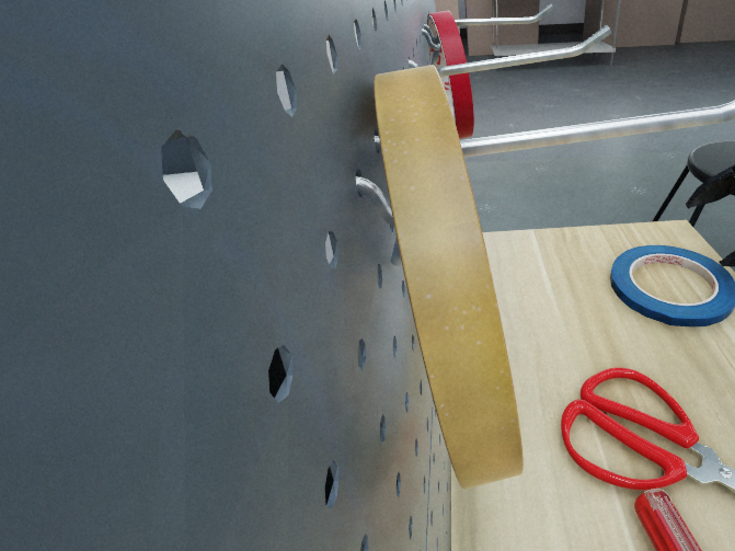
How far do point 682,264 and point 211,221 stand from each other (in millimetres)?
474

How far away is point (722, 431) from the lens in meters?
0.241

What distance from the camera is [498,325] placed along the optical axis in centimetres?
6.5

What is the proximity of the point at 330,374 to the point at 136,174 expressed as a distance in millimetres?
43

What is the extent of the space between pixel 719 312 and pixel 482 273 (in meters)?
0.377

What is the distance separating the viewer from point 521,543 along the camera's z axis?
23.6 cm

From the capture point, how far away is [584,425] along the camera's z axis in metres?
0.276

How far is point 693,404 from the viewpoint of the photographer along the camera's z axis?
26.1cm

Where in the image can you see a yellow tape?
(451, 286)

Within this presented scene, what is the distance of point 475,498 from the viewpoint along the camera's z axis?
26.3cm

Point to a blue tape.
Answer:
(641, 301)

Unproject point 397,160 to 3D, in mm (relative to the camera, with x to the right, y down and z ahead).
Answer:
(7, -20, 72)

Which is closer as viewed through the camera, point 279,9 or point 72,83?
point 72,83

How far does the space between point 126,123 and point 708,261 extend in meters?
0.486

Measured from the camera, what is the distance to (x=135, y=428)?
3.4 centimetres

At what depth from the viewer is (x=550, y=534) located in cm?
23.4

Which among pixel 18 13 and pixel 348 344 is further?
pixel 348 344

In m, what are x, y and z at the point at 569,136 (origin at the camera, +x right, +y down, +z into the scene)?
(0.047, -0.032, 0.086)

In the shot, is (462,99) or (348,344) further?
(462,99)

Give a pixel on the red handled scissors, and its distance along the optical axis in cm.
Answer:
[665,461], 23.3 cm
